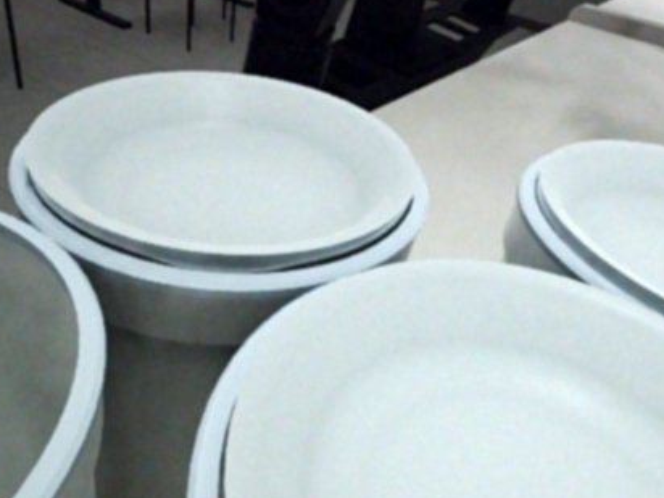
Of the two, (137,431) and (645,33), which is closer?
(137,431)

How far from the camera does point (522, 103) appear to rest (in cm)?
62.8

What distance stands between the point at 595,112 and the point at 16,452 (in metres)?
0.64

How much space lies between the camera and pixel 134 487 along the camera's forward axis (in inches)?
6.30

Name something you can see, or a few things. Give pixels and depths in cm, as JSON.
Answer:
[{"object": "dish", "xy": [160, 195], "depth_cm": 15.6}]

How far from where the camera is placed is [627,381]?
0.12 meters

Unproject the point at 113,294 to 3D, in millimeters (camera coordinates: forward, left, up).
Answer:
(117, 44, -9)

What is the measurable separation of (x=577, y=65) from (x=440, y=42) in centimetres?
21.2

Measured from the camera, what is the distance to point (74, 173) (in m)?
0.14

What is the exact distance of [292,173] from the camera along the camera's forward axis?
0.580 feet

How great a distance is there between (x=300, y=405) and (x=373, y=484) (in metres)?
0.02

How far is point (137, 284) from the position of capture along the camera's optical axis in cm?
11.3

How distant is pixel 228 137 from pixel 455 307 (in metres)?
0.10

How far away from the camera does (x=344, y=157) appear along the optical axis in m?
0.18

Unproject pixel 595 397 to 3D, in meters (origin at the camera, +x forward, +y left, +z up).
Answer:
(0.117, -0.052, -0.029)

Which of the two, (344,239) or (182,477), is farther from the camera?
(182,477)

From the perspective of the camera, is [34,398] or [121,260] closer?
[121,260]

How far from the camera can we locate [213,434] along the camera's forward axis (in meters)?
0.09
